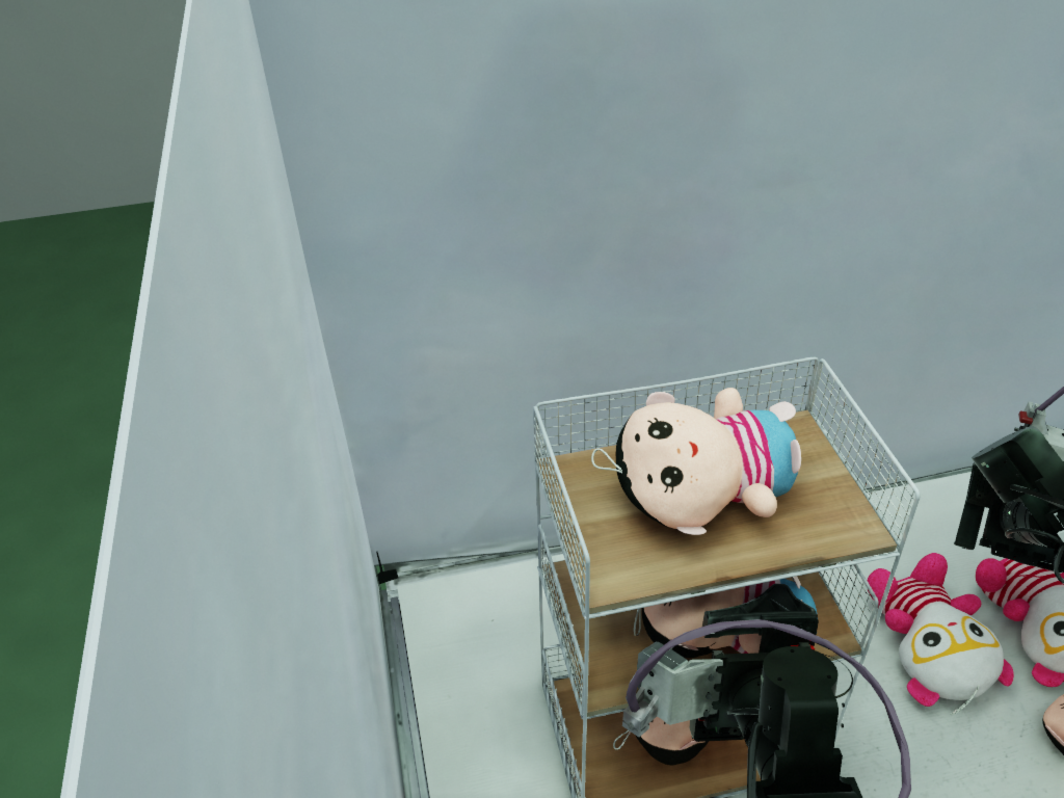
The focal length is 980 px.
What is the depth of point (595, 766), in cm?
117.2
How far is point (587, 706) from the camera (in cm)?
96.9
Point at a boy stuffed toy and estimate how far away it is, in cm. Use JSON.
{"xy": [741, 448], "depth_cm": 89.7}
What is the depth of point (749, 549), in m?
0.898
